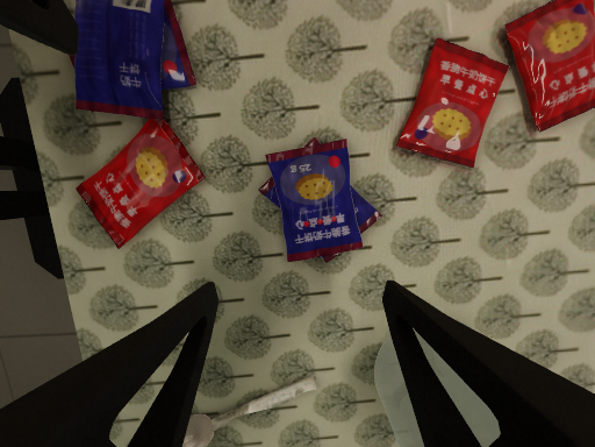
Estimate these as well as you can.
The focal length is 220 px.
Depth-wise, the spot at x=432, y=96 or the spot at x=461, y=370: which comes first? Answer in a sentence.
In the comparison between the spot at x=432, y=96 and the spot at x=461, y=370, the closer to the camera is the spot at x=461, y=370.

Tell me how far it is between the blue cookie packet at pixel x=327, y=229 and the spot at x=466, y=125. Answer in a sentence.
Measured point to point, the blue cookie packet at pixel x=327, y=229 and the spot at x=466, y=125 are 0.149 m apart.

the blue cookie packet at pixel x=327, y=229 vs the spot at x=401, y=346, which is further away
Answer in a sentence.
From the camera's viewpoint, the farther of the blue cookie packet at pixel x=327, y=229 and the spot at x=401, y=346 is the blue cookie packet at pixel x=327, y=229.

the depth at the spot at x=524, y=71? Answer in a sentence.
The distance between the lens and the spot at x=524, y=71 is 0.190 m.

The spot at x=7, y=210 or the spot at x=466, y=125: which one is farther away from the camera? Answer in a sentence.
Comparing how far the spot at x=7, y=210 and the spot at x=466, y=125 are from the camera, the farther is the spot at x=7, y=210.

